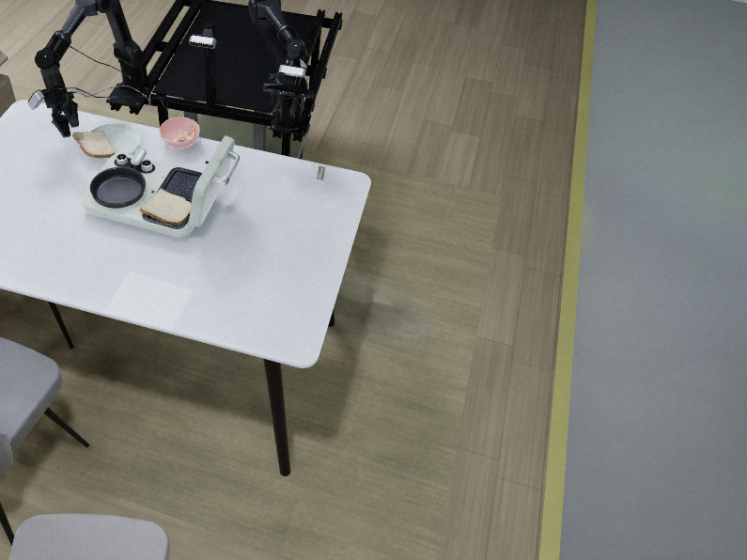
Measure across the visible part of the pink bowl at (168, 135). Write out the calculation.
True span ~ 12.8 cm
Edges: (159, 133), (199, 133)
Apparent span = 199 - 159 = 40 px
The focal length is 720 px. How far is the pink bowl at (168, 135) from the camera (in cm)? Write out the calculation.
Depth = focal length * true span / apparent span = 720 * 12.8 / 40 = 230.4 cm
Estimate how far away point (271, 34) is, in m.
2.405
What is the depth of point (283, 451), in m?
2.331
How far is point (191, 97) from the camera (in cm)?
262.8
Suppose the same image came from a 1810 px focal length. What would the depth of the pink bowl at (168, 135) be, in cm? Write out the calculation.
Depth = focal length * true span / apparent span = 1810 * 12.8 / 40 = 579.2 cm
